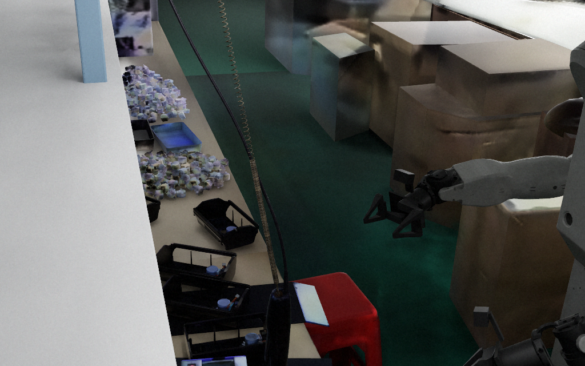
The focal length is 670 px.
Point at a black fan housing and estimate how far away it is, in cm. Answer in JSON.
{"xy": [167, 265], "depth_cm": 171.4}
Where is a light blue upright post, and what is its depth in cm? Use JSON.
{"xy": [88, 25], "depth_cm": 101.7}
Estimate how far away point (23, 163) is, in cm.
76.7
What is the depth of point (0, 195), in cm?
69.3
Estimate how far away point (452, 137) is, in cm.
333.1
